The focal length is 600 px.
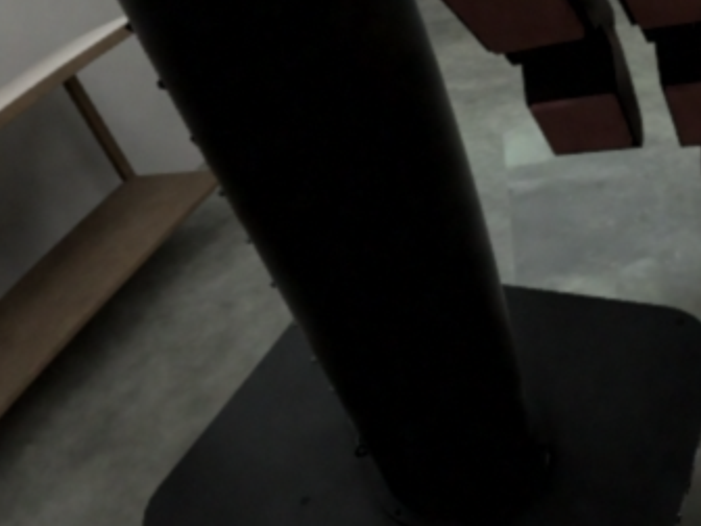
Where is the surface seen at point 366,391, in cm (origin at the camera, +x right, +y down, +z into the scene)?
(1.3, 9.8, 45.3)

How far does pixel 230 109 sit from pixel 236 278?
153.7cm

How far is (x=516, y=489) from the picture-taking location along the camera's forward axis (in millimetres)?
559

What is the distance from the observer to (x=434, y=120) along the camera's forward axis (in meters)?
0.35

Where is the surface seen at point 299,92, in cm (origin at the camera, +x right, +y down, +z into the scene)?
(-2.5, -8.8, 30.3)

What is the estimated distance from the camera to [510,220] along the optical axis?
157.2 cm

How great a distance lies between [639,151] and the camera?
159.9 centimetres

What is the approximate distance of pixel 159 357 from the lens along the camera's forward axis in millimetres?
1638

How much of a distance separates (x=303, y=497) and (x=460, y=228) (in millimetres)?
408

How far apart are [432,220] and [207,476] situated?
1.687 ft

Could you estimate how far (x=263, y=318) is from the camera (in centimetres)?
161.6

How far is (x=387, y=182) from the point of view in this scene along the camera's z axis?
1.125ft

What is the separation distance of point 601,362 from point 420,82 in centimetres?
45.8

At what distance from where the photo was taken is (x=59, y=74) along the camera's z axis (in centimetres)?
136.5

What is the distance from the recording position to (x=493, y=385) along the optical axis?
472 millimetres

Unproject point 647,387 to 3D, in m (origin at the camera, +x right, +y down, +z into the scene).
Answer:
(0.331, 0.133, 0.603)
